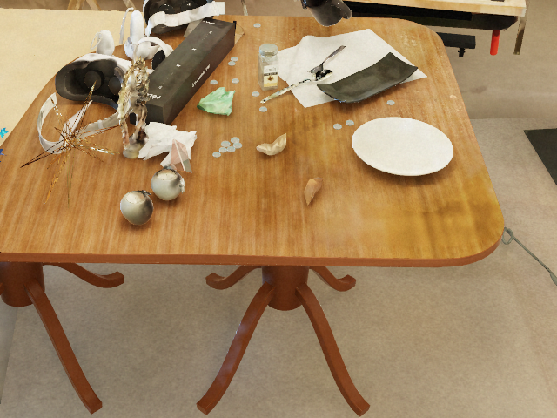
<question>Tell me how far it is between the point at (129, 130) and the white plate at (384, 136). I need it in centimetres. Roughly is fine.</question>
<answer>58 cm or so.</answer>
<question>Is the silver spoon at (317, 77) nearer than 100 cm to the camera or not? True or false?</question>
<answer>False.</answer>
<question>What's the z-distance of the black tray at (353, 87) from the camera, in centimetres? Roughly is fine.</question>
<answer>Its depth is about 213 cm.</answer>
